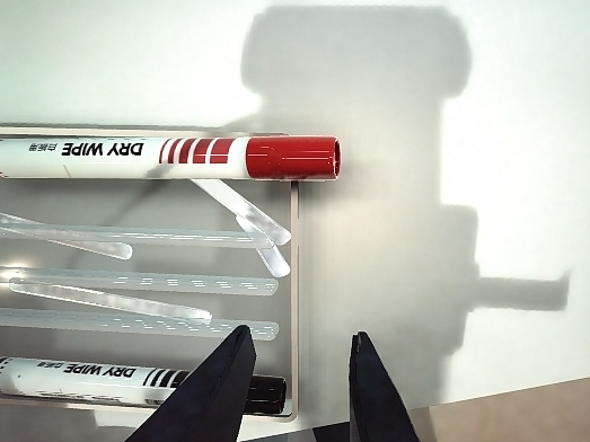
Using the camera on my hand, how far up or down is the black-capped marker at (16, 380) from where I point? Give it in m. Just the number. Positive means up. -0.064
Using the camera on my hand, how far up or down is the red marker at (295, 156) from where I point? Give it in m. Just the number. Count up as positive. 0.035
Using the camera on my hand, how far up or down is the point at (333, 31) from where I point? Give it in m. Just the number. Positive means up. 0.069
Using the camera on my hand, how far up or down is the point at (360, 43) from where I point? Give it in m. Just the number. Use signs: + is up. 0.065
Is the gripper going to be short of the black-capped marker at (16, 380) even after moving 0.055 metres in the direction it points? Nope
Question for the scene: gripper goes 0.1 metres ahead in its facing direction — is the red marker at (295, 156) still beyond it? Nope
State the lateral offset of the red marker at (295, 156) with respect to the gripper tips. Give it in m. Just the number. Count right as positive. -0.007
